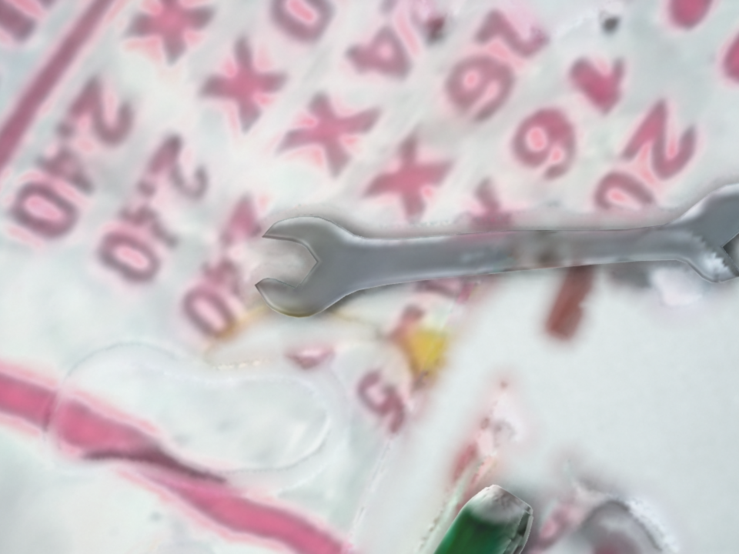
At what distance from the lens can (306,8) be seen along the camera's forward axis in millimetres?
697

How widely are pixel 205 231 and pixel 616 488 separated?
11.4 cm

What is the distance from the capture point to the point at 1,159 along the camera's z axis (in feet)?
2.274

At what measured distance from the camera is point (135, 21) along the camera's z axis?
0.698 metres

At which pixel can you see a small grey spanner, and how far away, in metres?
[716,225], 0.680 metres

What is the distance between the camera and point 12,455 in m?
0.681

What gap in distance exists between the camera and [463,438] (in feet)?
2.232

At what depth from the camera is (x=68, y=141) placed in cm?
69.4

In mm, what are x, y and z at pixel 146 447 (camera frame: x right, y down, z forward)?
(-52, 40, 682)

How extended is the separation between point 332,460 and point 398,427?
0.056ft

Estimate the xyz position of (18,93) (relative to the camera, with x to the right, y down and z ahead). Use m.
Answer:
(-0.084, -0.044, 0.695)

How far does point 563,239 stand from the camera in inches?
26.82

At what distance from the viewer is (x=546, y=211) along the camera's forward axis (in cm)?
68.8

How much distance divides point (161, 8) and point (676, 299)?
14.1 cm

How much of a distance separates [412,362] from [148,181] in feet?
0.250
